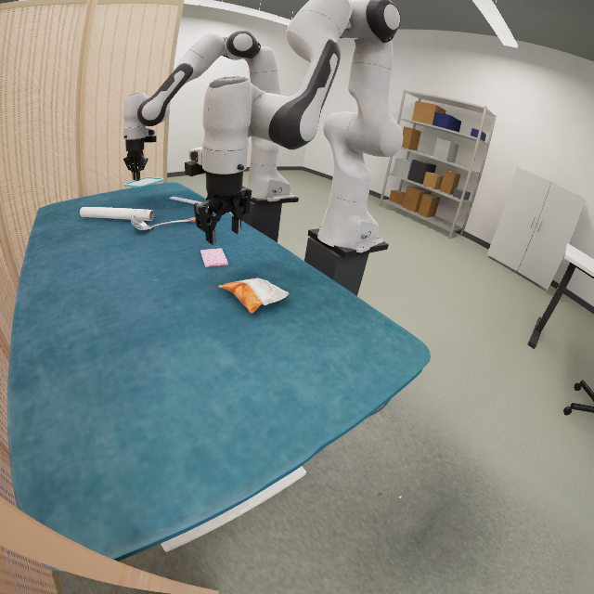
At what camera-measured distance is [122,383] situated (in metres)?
0.385

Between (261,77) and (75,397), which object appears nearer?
(75,397)

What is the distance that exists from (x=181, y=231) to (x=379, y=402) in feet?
2.393

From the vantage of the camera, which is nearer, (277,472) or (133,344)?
(277,472)

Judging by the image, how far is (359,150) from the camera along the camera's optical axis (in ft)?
2.427

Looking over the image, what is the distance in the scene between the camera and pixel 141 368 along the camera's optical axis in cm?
41.6

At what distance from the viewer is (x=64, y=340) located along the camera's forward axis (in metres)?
0.425

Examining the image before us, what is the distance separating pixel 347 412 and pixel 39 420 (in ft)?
1.466

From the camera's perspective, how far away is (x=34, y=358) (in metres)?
0.373

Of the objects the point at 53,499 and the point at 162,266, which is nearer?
the point at 53,499

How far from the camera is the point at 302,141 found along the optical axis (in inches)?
19.55

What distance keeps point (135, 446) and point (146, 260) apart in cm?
50.1

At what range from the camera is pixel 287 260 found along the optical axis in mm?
780

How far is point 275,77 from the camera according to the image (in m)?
0.923

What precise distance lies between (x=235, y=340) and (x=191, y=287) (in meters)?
0.189

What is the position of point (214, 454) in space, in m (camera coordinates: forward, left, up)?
(0.326, 0.100, -0.191)

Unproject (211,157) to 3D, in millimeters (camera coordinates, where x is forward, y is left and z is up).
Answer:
(494, 155, 252)

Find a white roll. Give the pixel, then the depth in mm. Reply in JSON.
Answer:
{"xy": [141, 213], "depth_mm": 878}

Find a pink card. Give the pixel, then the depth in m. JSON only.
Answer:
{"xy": [218, 254], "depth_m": 0.745}
